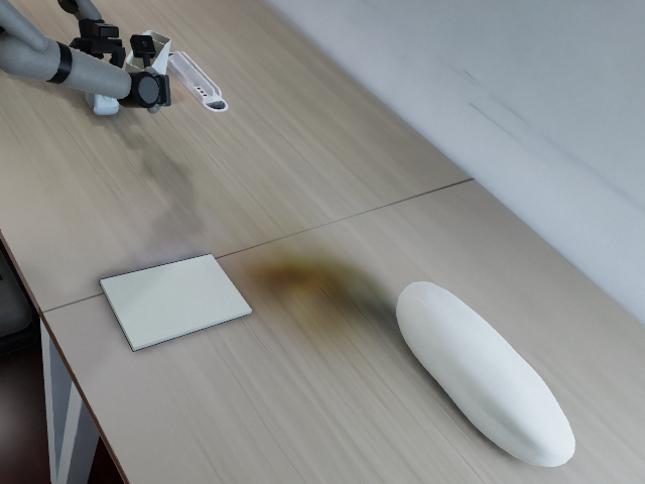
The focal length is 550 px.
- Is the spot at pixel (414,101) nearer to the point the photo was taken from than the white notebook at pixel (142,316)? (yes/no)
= No
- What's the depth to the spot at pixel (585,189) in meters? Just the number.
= 1.42
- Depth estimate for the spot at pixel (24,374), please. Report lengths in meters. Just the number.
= 1.56
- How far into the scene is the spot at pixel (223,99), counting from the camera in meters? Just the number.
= 1.50
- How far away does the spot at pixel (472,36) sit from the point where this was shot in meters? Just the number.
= 1.54
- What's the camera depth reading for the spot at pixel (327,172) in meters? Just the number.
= 1.40
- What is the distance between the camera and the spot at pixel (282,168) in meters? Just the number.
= 1.35
